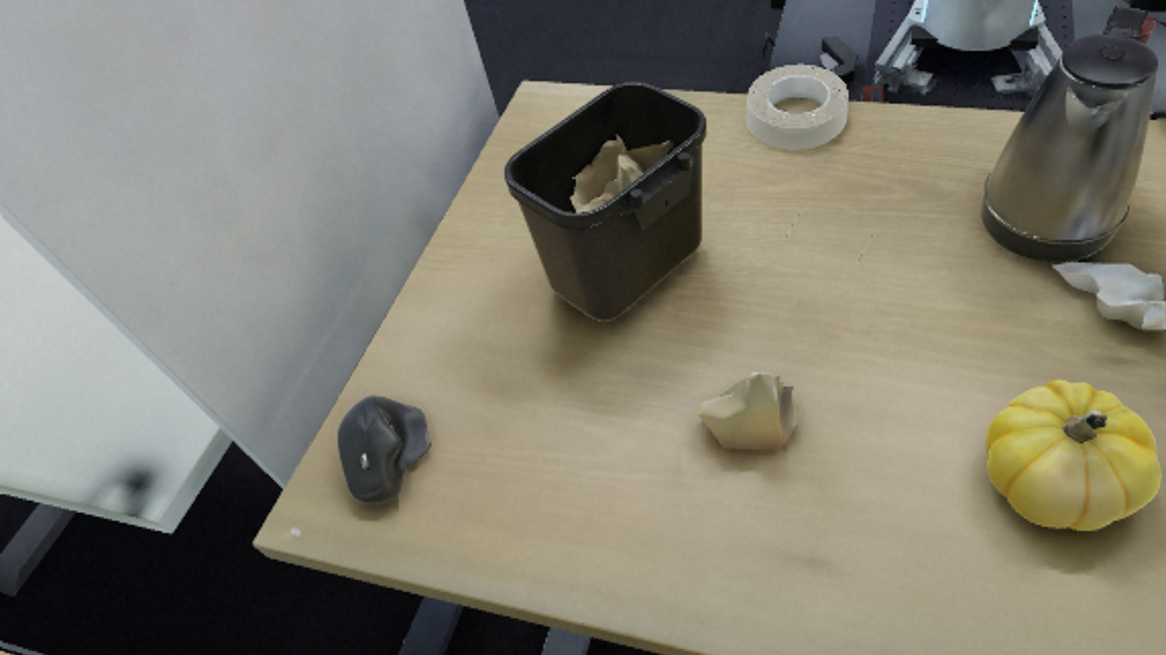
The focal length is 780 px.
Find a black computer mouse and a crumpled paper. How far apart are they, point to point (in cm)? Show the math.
Black computer mouse: pixel (387, 454), depth ~ 72.2 cm
Crumpled paper: pixel (774, 420), depth ~ 70.0 cm
Offset across the image ~ 35.7 cm
Depth offset = 72.2 - 70.0 = 2.2 cm
Total distance = sqrt(offset across the image**2 + depth offset**2) = sqrt(35.7**2 + 2.2**2) = 35.8 cm
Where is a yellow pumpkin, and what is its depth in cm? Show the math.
Position in the image: (1083, 470)
Edge pixels: (1015, 509), (1128, 408)
Span in pixels = sqrt((1128 - 1015)**2 + (509 - 408)**2) = 152 px
Physical span ~ 12.3 cm
Depth = focal length * physical span / span in pixels = 780 * 12.3 / 152 = 63.1 cm
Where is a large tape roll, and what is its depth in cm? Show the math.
Position in the image: (784, 137)
Edge pixels: (747, 107), (848, 107)
Span in pixels = 848 - 747 = 101 px
Physical span ~ 12.3 cm
Depth = focal length * physical span / span in pixels = 780 * 12.3 / 101 = 95.0 cm
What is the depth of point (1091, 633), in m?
0.60
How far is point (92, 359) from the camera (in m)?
0.89
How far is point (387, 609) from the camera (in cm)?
157.4
